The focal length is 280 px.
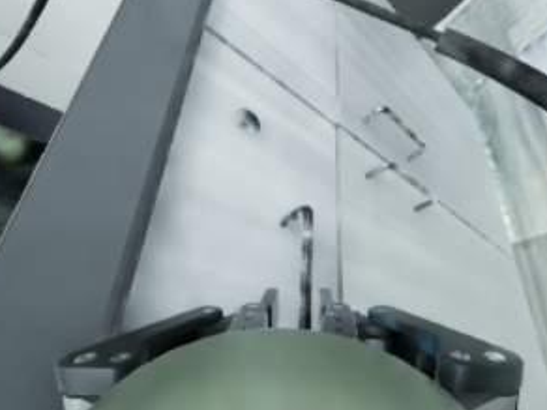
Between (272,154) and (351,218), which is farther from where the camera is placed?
(351,218)

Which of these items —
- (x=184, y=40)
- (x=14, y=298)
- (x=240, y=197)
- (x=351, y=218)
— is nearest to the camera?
(x=14, y=298)

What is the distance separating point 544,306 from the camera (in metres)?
0.539

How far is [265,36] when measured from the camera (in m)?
0.316

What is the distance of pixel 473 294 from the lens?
363 millimetres

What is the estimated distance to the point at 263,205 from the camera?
0.220 meters

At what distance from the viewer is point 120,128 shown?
0.173 metres

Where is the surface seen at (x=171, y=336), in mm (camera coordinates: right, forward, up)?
(-36, 100, -50)

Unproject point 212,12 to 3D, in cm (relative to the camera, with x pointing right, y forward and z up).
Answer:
(-4.4, 28.3, 15.1)

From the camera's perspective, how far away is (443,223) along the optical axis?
396 millimetres

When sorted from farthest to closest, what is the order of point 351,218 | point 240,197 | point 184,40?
point 351,218, point 184,40, point 240,197

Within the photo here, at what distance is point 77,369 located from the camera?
0.075 m

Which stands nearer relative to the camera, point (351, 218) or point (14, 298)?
point (14, 298)

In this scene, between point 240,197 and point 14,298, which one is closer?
point 14,298

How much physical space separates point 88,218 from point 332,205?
0.190 meters

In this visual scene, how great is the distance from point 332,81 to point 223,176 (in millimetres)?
223

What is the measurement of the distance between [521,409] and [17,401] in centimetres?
54.7

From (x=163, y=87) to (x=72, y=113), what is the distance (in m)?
0.058

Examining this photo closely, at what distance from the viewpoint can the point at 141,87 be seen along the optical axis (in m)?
0.194

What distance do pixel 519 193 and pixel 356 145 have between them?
0.671m

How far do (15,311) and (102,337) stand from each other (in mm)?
46

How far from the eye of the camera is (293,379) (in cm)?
2.5

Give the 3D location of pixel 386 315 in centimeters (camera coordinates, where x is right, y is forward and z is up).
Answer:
(4.7, 10.3, -4.6)
